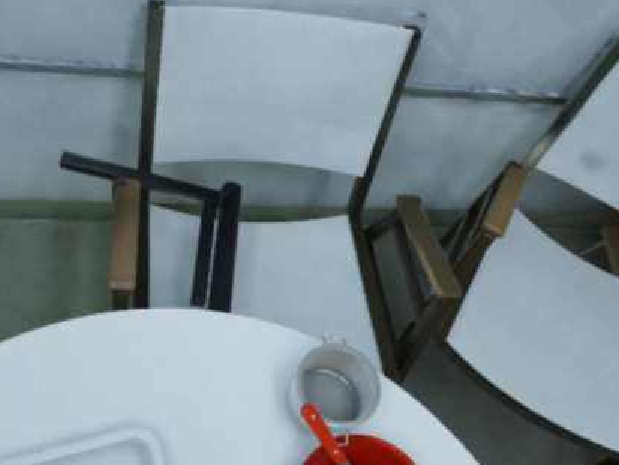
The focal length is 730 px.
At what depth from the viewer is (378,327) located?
1.31m

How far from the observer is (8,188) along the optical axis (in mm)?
1578

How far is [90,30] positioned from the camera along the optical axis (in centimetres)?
120.0

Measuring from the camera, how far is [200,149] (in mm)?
1324

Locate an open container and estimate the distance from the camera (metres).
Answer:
[342,404], 0.912 metres

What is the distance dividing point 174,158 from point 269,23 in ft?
0.98

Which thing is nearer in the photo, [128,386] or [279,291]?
[128,386]

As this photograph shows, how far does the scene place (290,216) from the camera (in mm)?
1839

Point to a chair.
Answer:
[315,86]

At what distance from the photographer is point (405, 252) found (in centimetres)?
131.3

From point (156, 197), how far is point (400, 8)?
0.73 metres

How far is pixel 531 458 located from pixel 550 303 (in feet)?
1.44

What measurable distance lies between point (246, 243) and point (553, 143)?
0.65 meters

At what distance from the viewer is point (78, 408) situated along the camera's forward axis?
32.62 inches

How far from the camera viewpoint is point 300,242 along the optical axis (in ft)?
4.76

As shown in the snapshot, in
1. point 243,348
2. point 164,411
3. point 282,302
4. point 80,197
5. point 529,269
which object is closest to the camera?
point 164,411

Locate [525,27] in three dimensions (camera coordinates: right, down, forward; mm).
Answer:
(384, -364, 1338)

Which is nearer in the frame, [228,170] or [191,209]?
[228,170]

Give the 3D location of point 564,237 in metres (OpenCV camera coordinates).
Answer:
(0.708, 0.015, 2.083)
